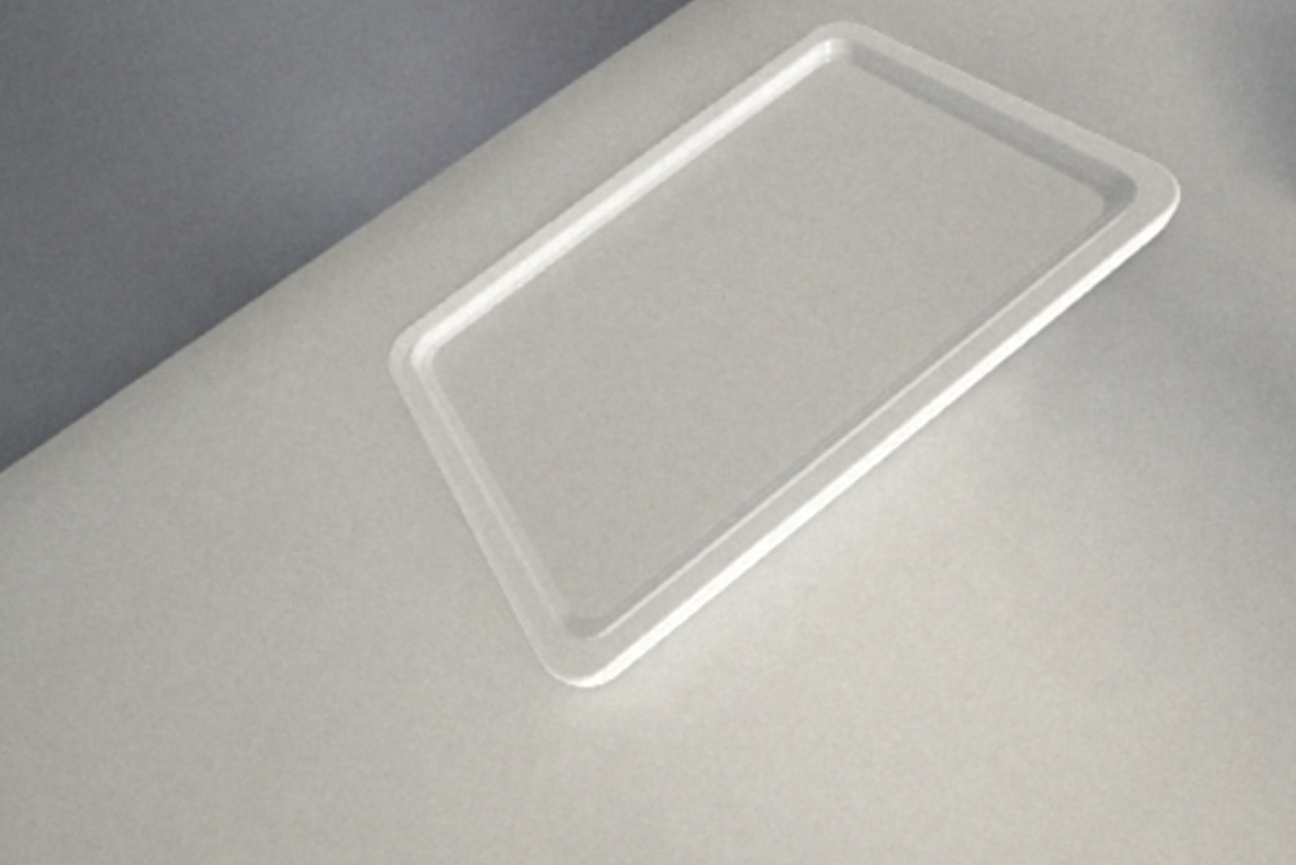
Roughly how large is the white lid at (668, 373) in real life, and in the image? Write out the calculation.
Actual size ≈ 32.2 cm
Edges: (475, 531), (1010, 95)
Size in pixels = √((1010 - 475)² + (531 - 95)²) = 690 px
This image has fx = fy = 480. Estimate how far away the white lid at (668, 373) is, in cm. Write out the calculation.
Depth = focal length · actual size / size in pixels = 480 · 32.2 / 690 = 22.4 cm
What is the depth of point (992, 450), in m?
0.186
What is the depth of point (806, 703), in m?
0.169
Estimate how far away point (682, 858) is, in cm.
16.0
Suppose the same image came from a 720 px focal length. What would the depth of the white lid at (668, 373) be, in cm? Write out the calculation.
Depth = focal length · actual size / size in pixels = 720 · 32.2 / 690 = 33.6 cm
